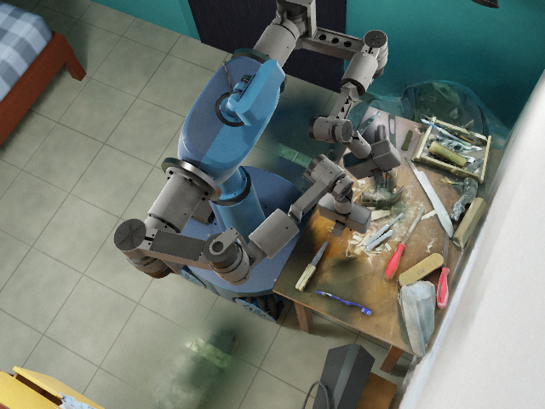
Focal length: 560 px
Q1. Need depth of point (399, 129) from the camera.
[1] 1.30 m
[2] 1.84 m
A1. [2]

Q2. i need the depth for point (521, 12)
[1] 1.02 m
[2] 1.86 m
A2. [2]

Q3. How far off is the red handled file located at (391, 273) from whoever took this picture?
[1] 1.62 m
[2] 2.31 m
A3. [1]

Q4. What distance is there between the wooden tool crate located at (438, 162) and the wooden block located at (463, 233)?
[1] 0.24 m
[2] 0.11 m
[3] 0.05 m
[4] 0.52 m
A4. [1]

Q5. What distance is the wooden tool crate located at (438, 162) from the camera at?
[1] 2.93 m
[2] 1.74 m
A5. [2]

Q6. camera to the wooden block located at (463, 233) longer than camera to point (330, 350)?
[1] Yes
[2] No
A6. [2]

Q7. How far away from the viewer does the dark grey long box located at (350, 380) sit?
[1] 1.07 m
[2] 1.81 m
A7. [2]

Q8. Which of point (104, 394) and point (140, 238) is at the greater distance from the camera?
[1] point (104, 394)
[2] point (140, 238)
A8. [1]

